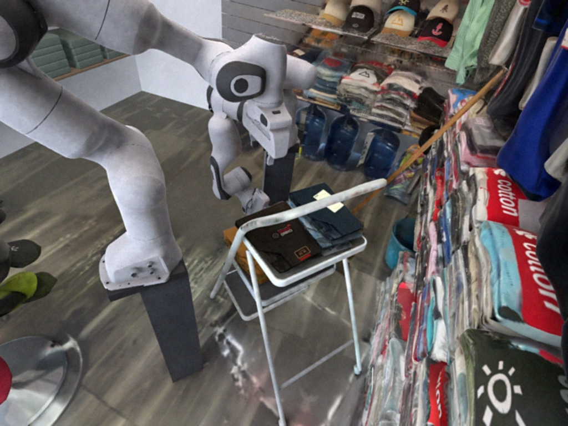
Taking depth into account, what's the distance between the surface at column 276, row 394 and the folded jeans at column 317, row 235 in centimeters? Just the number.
67.8
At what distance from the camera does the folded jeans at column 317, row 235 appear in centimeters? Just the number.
107.8
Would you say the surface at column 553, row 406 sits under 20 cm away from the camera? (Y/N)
N
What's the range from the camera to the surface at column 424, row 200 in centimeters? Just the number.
154.5
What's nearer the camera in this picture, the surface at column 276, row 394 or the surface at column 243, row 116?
surface at column 243, row 116
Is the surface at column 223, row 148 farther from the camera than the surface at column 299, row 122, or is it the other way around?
surface at column 299, row 122
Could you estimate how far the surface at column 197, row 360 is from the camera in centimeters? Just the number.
135.9
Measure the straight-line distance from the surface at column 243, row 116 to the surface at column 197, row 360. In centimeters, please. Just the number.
106.9
